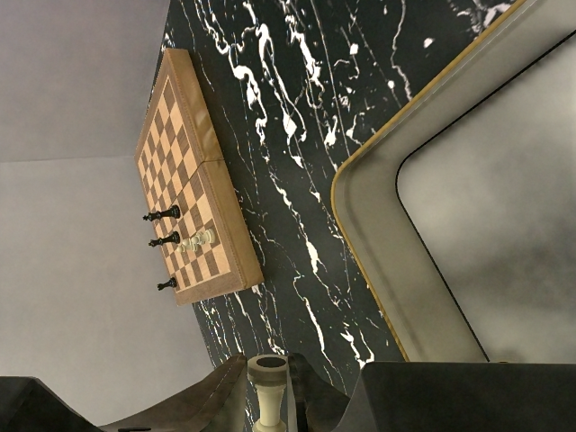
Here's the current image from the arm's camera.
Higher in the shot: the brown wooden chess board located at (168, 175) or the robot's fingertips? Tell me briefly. The brown wooden chess board located at (168, 175) is higher in the shot.
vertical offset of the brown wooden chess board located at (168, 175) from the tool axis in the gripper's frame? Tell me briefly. It's 6.9 cm down in the gripper's frame.
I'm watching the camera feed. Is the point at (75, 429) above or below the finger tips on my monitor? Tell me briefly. In the frame, the point at (75, 429) is below the finger tips.
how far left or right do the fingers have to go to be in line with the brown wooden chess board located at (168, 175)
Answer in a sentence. The off-center distance of the brown wooden chess board located at (168, 175) from the gripper centerline is 15.9 cm left.
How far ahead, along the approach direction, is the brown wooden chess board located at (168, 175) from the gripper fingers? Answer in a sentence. Projected onto the approach axis, the distance from the fingertips to the brown wooden chess board located at (168, 175) comes to 33.1 cm.
